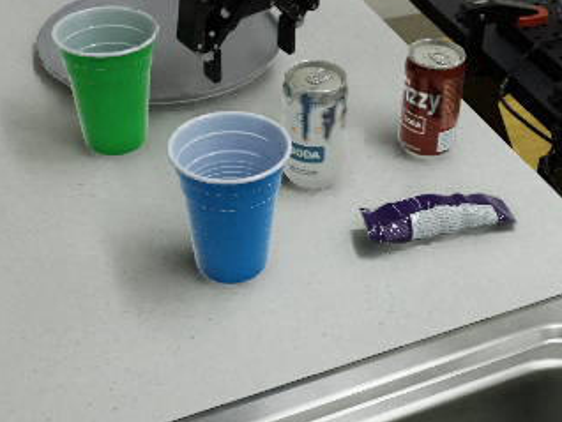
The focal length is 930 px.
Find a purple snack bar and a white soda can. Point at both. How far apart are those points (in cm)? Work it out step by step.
Purple snack bar: pixel (470, 216), depth ≈ 79.1 cm
White soda can: pixel (315, 158), depth ≈ 81.5 cm
Gap across the image ≈ 14.2 cm
Depth gap = 81.5 - 79.1 = 2.4 cm
Distance = √(gap across the image² + depth gap²) = √(14.2² + 2.4²) = 14.4 cm
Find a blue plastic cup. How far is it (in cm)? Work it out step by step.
Location: (235, 198)
Opposite edges: (219, 111), (262, 270)
Size in pixels = √((262 - 219)² + (270 - 111)²) = 165 px
True size ≈ 12.9 cm
Depth = focal length · true size / size in pixels = 930 · 12.9 / 165 = 72.7 cm
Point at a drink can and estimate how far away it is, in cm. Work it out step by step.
Location: (425, 82)
Opposite edges: (426, 158), (437, 39)
Size in pixels = √((437 - 426)² + (158 - 39)²) = 120 px
True size ≈ 11.3 cm
Depth = focal length · true size / size in pixels = 930 · 11.3 / 120 = 87.6 cm
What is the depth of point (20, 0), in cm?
110.8
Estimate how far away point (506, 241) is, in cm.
79.7
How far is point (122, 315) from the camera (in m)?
0.696
